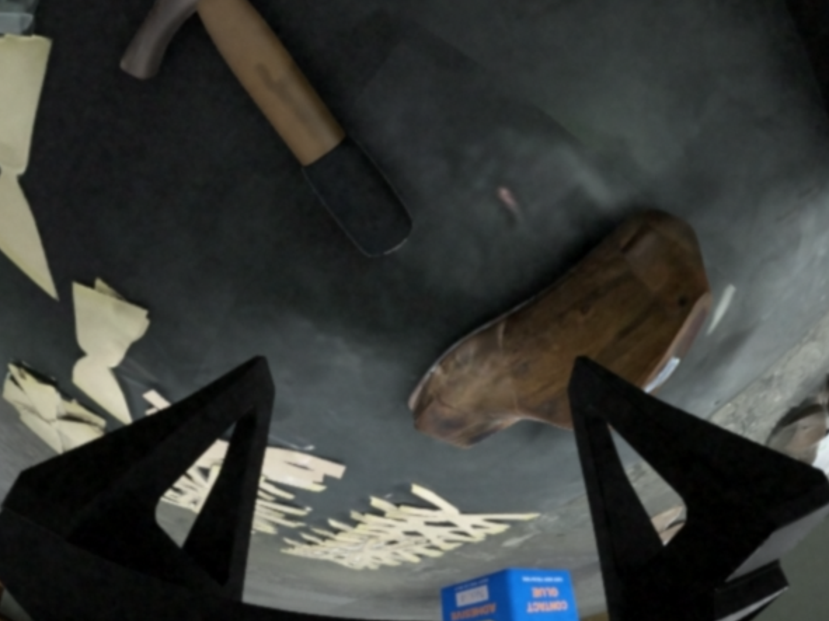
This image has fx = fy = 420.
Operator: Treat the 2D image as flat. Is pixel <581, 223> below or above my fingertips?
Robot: Above
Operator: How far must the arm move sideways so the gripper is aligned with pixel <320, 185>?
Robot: Left 49 mm
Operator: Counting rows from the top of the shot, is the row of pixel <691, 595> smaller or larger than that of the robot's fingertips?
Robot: Larger
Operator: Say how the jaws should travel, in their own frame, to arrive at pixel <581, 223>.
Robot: Right 96 mm, down 13 mm and forward 139 mm
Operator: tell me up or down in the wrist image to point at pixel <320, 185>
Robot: Up
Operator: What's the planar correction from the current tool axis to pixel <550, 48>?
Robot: Right 65 mm and up 89 mm
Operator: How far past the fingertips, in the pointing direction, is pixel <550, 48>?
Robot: 128 mm
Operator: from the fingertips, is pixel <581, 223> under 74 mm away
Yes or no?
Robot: No
